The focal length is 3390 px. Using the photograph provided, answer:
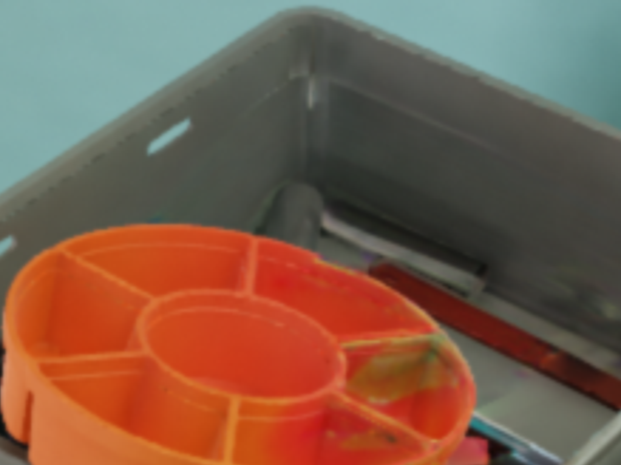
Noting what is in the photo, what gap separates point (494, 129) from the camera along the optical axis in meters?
2.004

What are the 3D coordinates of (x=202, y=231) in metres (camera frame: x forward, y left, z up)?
(1.804, 0.057, 0.001)

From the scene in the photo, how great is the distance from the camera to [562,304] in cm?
203.4

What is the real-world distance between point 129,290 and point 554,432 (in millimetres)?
332

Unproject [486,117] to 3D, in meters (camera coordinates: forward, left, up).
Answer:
(2.004, -0.104, 0.068)

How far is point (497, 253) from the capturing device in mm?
2048

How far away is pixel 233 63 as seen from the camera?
200.6cm

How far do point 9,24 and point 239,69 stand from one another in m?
0.502

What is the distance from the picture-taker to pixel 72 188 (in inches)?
75.15

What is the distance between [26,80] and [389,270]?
0.517 m

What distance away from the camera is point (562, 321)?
6.675ft

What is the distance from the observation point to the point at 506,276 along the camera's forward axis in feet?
6.733

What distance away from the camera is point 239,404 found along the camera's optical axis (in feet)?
5.445

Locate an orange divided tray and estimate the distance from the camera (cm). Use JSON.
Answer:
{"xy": [350, 384], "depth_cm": 174.9}
